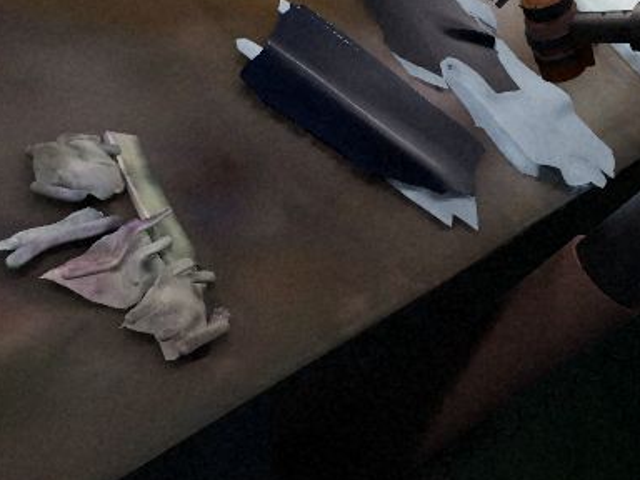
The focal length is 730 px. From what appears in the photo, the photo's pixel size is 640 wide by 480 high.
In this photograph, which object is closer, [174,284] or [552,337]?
[174,284]

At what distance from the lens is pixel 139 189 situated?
0.780m

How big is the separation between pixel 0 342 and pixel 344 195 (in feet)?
1.725

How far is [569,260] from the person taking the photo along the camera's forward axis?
1.350m

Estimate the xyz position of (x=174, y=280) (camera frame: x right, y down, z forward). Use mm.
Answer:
(-143, 40, 709)

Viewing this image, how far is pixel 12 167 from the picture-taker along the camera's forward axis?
0.711m

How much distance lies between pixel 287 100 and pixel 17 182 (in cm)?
43.7

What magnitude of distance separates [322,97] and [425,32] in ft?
1.767

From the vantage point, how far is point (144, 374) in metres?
0.646

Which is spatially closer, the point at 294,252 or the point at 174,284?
the point at 174,284

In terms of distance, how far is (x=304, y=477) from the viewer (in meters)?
1.697

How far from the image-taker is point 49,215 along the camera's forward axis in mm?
699

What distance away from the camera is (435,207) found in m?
1.089

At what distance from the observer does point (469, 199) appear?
1170mm

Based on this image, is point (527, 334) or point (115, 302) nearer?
point (115, 302)

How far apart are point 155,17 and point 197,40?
0.215ft

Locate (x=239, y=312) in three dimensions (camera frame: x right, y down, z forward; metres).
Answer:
(-0.084, 0.076, 0.757)

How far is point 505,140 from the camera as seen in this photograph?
4.574ft

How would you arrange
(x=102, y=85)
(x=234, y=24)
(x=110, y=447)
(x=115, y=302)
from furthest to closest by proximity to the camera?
(x=234, y=24) > (x=102, y=85) > (x=115, y=302) > (x=110, y=447)

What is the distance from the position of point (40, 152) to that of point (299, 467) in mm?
1193

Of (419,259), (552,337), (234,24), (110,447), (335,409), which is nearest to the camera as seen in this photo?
(110,447)

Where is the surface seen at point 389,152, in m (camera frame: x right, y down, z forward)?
(0.100, -0.127, 1.074)

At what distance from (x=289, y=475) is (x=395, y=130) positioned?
0.901 m
